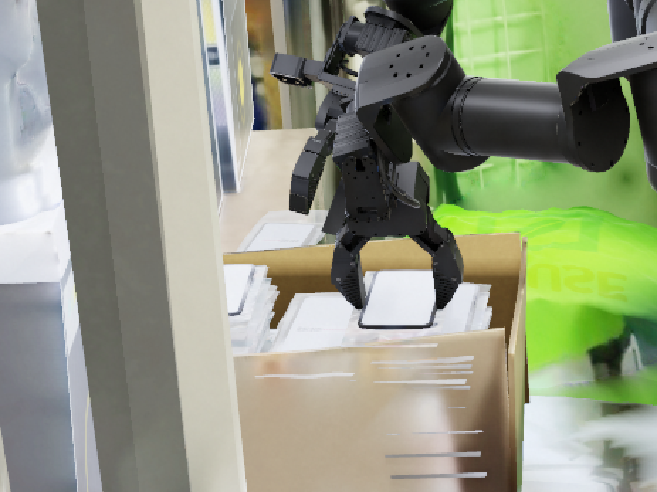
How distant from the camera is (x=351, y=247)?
3102mm

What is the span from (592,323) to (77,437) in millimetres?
1270

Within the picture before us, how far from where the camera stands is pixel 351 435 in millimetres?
3104

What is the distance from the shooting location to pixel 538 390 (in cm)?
422.4

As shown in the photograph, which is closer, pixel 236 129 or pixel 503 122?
pixel 503 122

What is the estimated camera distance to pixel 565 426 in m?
4.14

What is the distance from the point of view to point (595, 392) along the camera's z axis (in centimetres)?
420.1

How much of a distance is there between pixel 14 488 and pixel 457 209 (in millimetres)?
1558

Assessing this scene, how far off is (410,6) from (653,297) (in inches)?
25.68

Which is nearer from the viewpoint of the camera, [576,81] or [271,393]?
[576,81]

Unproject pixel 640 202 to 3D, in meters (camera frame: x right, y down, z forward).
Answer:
(0.467, -0.066, 4.527)

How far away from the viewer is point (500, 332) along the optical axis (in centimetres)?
304.7

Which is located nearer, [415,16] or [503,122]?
[503,122]

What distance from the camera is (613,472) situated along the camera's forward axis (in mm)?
4009

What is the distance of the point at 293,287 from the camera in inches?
133.65

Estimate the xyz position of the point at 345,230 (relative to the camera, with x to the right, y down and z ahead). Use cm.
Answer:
(1.7, -1.6, 308.5)

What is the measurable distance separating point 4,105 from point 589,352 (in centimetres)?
144.0

